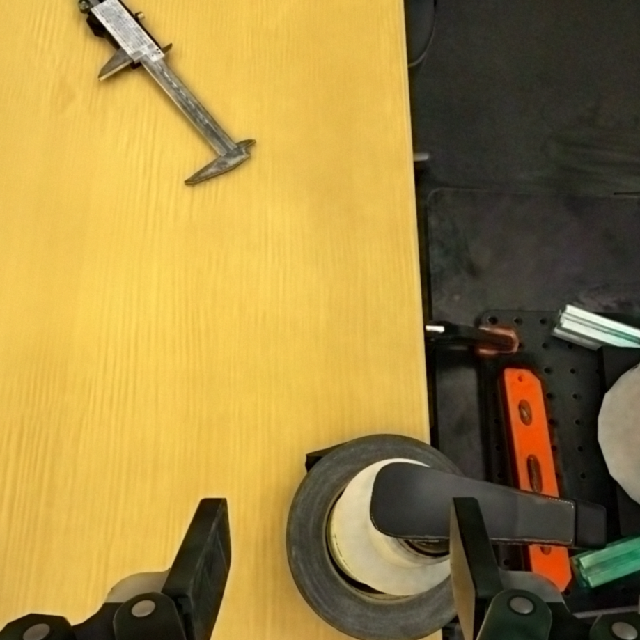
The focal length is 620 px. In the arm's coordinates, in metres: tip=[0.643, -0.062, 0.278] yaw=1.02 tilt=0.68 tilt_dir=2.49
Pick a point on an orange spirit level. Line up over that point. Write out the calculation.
Orange spirit level: pixel (526, 473)
Going straight down, the gripper lands at: (317, 538)
Error right in the picture ≈ 0.184 m
Error up in the picture ≈ 0.058 m
Picture right, in the arm's axes = (cos(yaw), sin(yaw)) = (cos(1.02), sin(1.02)) = (0.523, 0.852)
Picture up, in the arm's axes = (-sin(yaw), cos(yaw)) = (-0.852, 0.523)
Move = error right × picture right + error up × picture up = 0.184 × (0.523, 0.852) + 0.058 × (-0.852, 0.523) = (0.047, 0.187) m
Target = tip + move = (0.643, -0.062) + (0.047, 0.187) = (0.690, 0.125) m
Distance to move = √(0.047² + 0.187²) = 0.193 m
Already lined up (within 0.02 m)? 0.193 ≥ 0.02, so no
